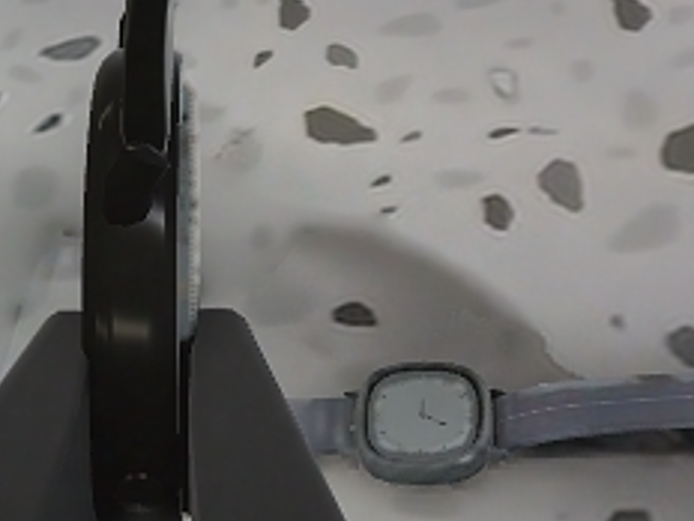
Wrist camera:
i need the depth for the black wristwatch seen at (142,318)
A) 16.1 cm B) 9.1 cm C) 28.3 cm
B
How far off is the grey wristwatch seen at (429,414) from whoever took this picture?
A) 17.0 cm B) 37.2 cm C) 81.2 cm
B
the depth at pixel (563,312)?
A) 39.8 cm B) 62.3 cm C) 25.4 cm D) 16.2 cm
A
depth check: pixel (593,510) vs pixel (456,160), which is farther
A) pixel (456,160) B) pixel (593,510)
A
